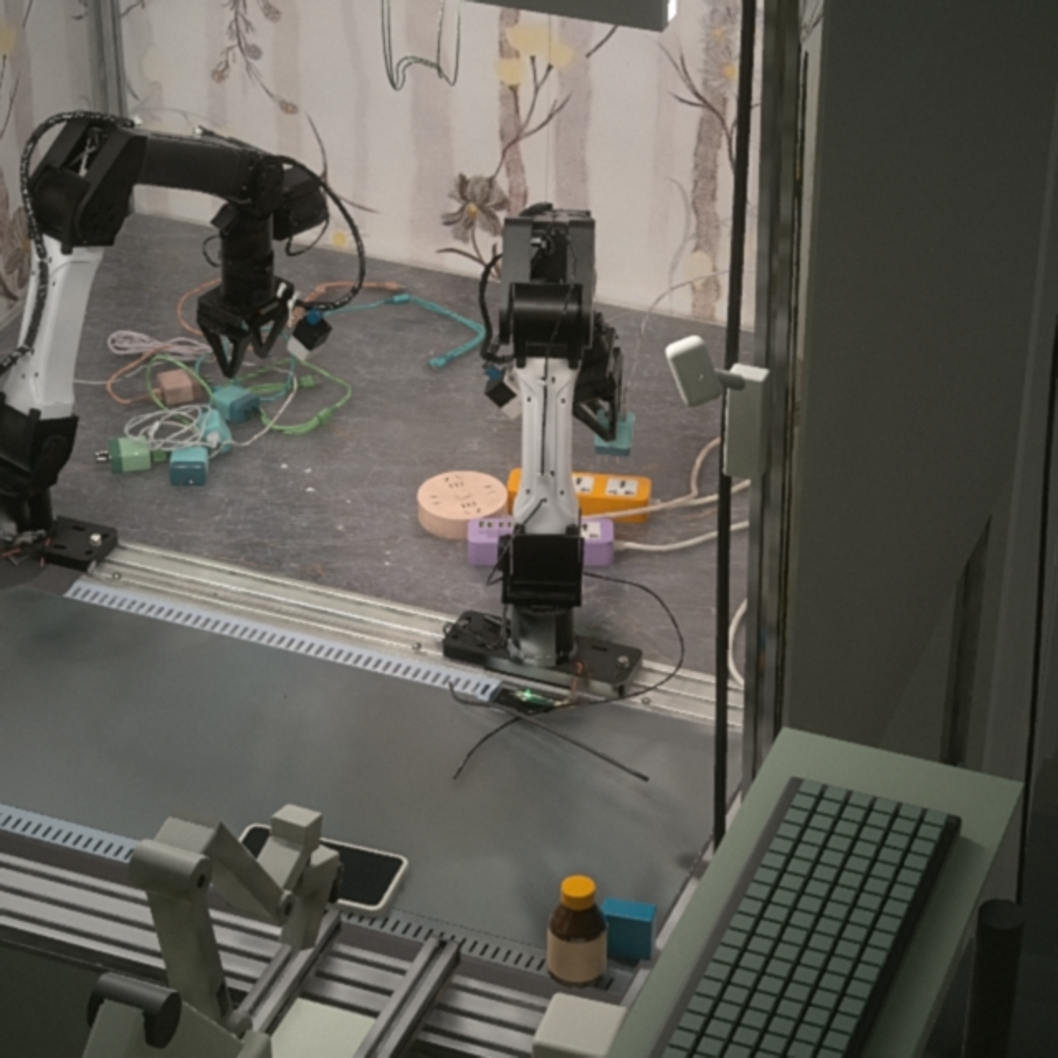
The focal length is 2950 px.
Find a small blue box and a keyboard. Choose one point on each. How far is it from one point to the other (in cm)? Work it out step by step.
Small blue box: pixel (629, 931), depth ≈ 265.8 cm
Keyboard: pixel (835, 891), depth ≈ 219.3 cm
Gap across the image ≈ 16.6 cm
Depth gap = 265.8 - 219.3 = 46.5 cm
Total distance = √(gap across the image² + depth gap²) = √(16.6² + 46.5²) = 49.4 cm
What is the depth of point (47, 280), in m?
3.113
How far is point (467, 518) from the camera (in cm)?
324.7
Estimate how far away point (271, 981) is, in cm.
262.6
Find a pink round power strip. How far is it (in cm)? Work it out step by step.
Pixel: (453, 509)
Edges: (418, 505), (507, 505)
Apparent size = 507 - 418 = 89 px
Real size ≈ 9.8 cm
Depth = focal length × real size / apparent size = 2950 × 9.8 / 89 = 324.8 cm
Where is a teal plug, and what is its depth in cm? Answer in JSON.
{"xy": [617, 447], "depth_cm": 326.2}
